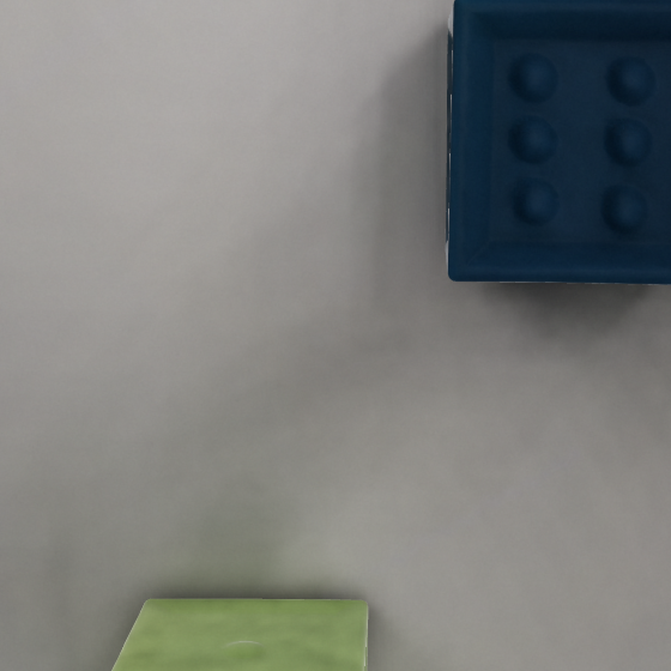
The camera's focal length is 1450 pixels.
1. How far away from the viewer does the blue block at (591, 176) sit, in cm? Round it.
Around 28 cm
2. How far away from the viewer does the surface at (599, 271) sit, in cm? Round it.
Around 28 cm
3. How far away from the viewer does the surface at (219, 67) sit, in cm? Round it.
Around 33 cm
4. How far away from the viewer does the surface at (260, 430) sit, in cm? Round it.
Around 34 cm
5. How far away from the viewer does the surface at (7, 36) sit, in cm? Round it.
Around 33 cm
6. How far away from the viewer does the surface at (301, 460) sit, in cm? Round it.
Around 35 cm
